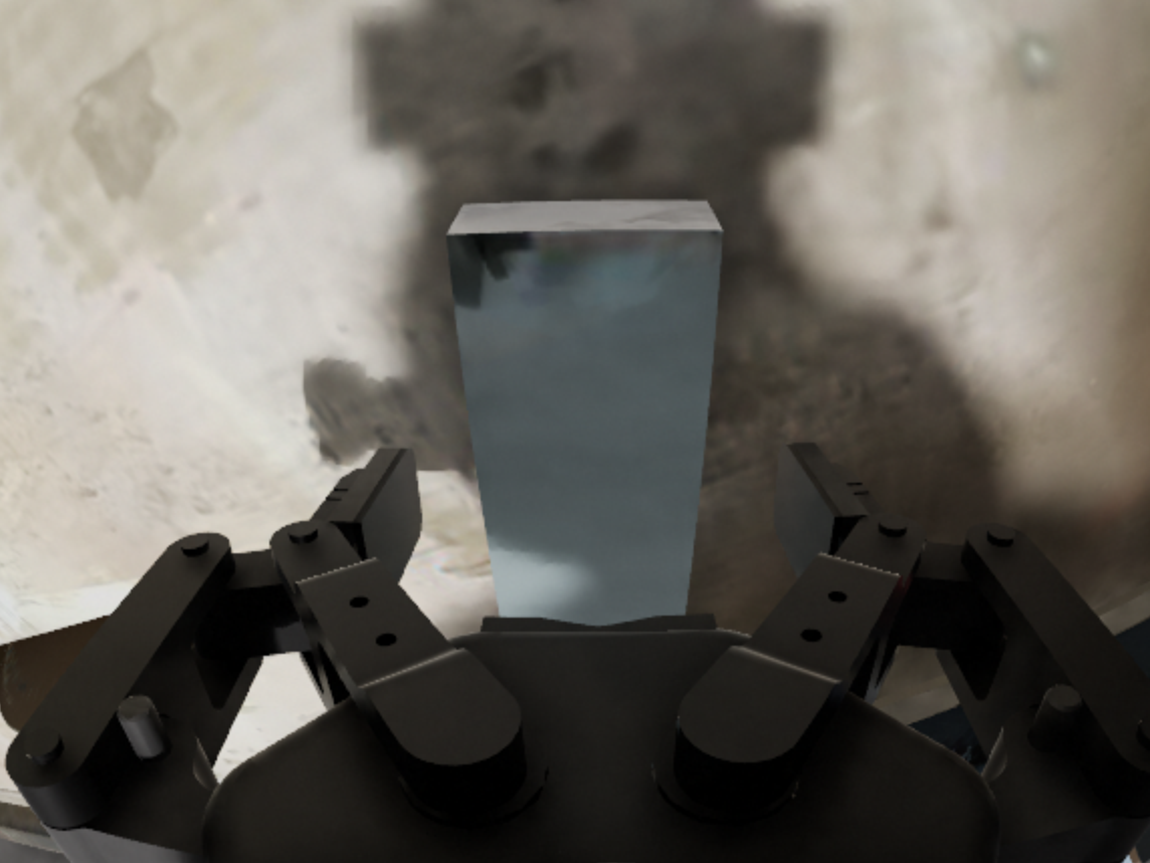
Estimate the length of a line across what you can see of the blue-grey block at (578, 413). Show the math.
Real size ~ 5.0 cm
Opposite edges: (468, 413), (707, 413)
Apparent size = 707 - 468 = 239 px
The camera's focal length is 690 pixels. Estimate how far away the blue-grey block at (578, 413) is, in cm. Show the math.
Depth = focal length * real size / apparent size = 690 * 5.0 / 239 = 14.4 cm
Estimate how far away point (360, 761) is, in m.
0.06
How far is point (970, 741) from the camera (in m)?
0.23
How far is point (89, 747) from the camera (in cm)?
5.5
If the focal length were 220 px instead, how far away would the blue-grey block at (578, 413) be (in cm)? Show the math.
Depth = focal length * real size / apparent size = 220 * 5.0 / 239 = 4.6 cm
